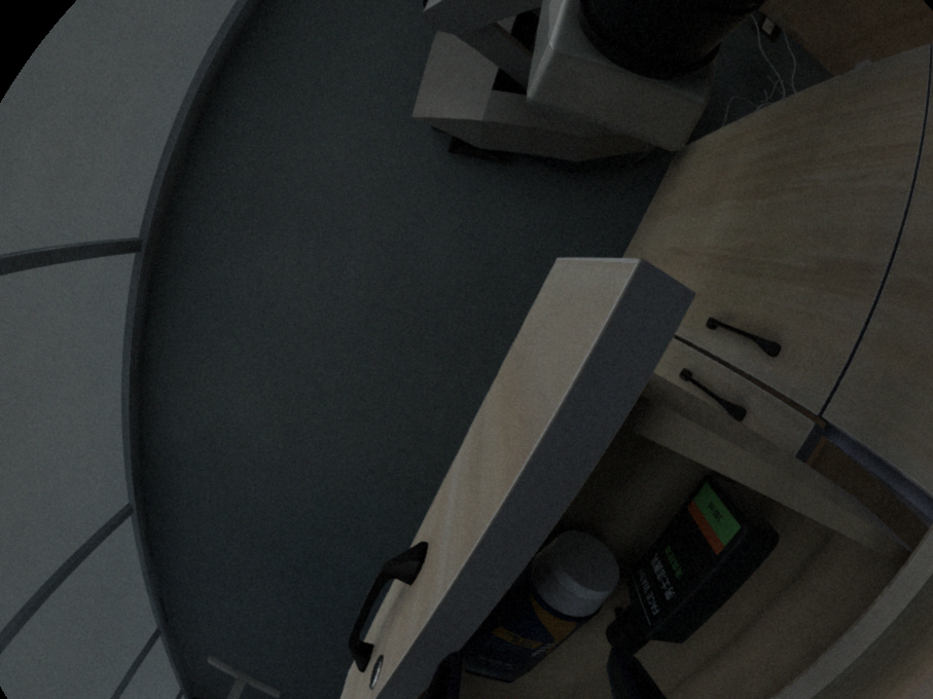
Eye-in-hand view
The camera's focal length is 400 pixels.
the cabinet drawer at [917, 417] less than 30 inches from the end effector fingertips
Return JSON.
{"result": true}
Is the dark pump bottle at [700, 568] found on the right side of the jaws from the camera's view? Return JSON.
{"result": true}
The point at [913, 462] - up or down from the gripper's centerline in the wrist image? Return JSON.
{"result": "up"}
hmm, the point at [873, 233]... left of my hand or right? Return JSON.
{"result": "right"}
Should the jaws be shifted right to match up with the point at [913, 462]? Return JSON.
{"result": true}
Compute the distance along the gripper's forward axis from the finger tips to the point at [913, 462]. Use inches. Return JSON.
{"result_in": 2.1}
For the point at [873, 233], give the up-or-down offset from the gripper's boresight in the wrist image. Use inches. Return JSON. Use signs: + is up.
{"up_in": 8.2}
